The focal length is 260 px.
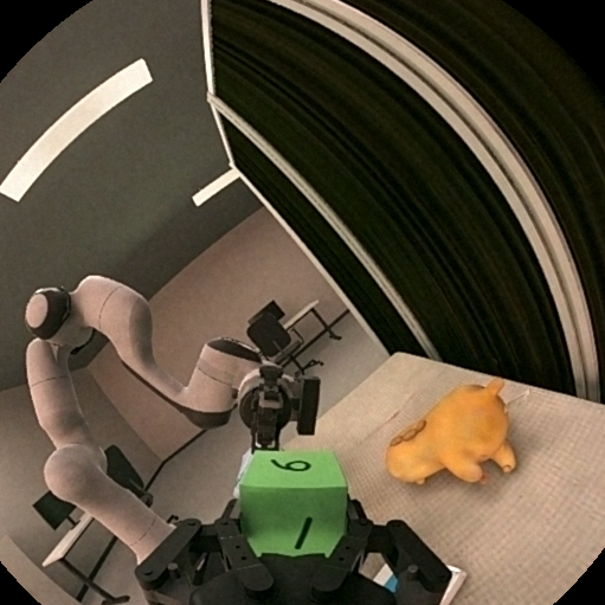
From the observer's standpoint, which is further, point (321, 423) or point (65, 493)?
point (321, 423)

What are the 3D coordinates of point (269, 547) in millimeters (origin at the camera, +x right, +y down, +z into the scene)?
(-20, 155, 114)

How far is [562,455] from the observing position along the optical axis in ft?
0.51

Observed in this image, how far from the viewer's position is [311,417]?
36.7 centimetres

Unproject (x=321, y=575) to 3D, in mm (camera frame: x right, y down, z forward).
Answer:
(8, 105, 61)

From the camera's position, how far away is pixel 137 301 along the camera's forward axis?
43.7cm

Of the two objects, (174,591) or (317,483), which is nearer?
(174,591)

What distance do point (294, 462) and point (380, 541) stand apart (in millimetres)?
86

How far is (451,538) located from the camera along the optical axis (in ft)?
0.58

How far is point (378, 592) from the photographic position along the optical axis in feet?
0.17

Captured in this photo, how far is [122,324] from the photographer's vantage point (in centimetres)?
40.4

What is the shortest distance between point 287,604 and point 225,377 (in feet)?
1.30

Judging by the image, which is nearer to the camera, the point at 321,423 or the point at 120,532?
the point at 120,532

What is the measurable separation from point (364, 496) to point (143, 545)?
46.3cm

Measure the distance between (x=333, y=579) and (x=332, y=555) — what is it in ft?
0.06

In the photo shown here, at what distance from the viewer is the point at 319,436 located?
2.046ft

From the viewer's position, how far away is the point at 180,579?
0.06m
